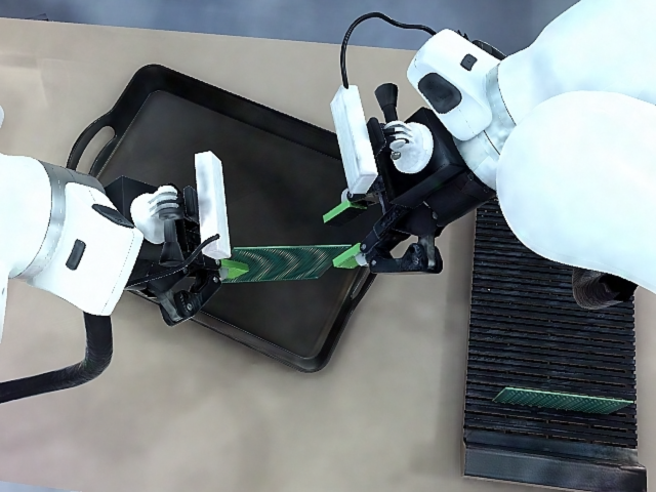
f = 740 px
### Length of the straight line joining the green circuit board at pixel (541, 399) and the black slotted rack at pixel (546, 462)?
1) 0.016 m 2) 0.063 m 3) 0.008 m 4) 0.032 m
2

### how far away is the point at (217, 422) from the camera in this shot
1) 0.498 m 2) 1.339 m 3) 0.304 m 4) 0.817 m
4

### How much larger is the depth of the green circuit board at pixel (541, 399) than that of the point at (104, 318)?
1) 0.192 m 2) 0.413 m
1

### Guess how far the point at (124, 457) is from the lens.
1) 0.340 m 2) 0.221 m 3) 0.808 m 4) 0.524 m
3

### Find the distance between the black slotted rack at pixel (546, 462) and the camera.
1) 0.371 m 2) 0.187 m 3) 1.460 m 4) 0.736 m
4

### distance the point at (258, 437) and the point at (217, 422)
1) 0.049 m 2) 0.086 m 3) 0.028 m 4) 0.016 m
1

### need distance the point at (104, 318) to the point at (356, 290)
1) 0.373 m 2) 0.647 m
1

